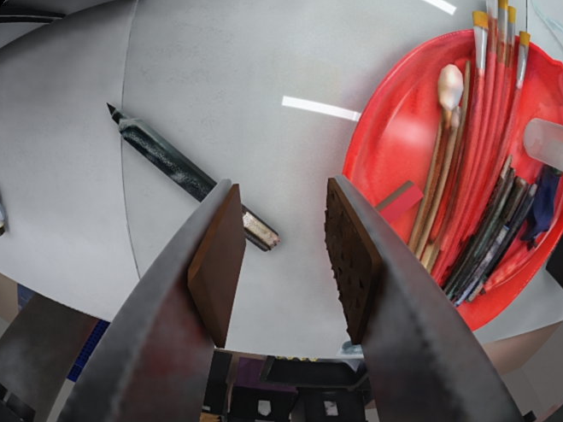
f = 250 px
[request] How much should the claw move across and up or down to aim at the surface at 407,2? Round it. Reply in plain English.
[reply] Move 7 centimetres to the right and 11 centimetres up.
[request] Give me the in-plane correction for aiming the gripper at the dark pen at 504,176. Round it. Reply in plain English.
[reply] Shift 16 centimetres to the right and 1 centimetre up.
[request] Sighting down the gripper, is the dark utility knife at 202,184 within 2 centimetres of that line? (Y/N)
[reply] N.
